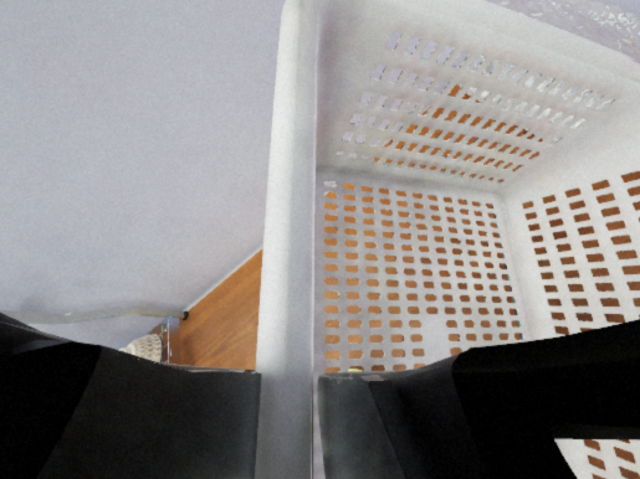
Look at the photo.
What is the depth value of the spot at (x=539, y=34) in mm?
The estimated depth of the spot at (x=539, y=34) from the camera is 131 mm.

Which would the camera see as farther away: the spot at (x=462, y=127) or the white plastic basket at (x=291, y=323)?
Between the spot at (x=462, y=127) and the white plastic basket at (x=291, y=323), the one lying at greater depth is the spot at (x=462, y=127).

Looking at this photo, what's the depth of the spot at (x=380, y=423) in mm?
The photo places the spot at (x=380, y=423) at a depth of 19 mm.

